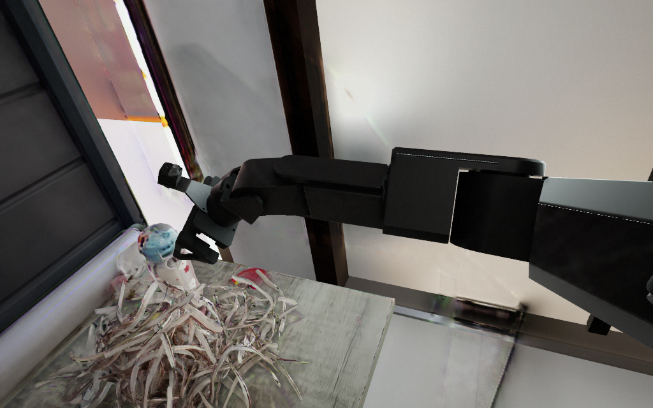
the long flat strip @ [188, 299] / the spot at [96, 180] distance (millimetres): 403
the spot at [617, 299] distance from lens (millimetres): 191
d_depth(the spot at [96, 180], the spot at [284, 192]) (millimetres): 311
